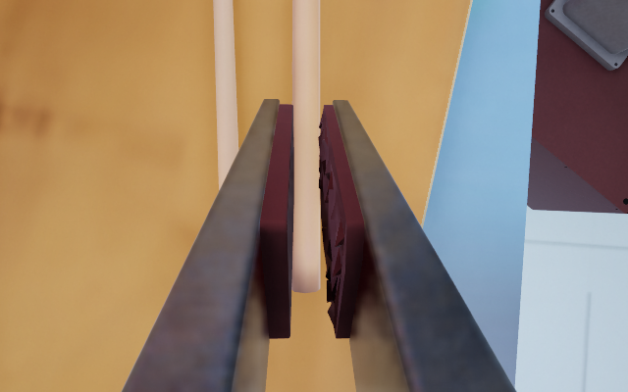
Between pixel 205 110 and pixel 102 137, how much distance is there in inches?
1.29

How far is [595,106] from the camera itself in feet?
2.107

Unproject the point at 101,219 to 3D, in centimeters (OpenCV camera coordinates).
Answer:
(-6.6, 0.7, 10.2)

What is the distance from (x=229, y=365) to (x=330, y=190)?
1.30 inches

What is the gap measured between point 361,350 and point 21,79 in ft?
0.417

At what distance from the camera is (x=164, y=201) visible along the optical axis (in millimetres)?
103

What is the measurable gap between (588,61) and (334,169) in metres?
0.839

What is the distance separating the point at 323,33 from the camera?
0.350ft

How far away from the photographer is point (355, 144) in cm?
5.2

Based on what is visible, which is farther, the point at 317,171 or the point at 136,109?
the point at 136,109

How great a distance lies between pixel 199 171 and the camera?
0.342ft

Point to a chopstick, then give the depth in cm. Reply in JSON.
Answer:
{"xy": [224, 22], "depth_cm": 9.9}

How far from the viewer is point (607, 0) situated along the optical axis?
560mm

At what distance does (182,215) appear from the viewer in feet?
0.340

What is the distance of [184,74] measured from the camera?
104mm

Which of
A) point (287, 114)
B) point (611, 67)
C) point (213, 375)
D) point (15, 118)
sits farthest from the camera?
point (611, 67)

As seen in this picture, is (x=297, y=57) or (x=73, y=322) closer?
(x=297, y=57)

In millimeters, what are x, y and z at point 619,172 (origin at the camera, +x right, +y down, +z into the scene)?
(597, -45, 643)
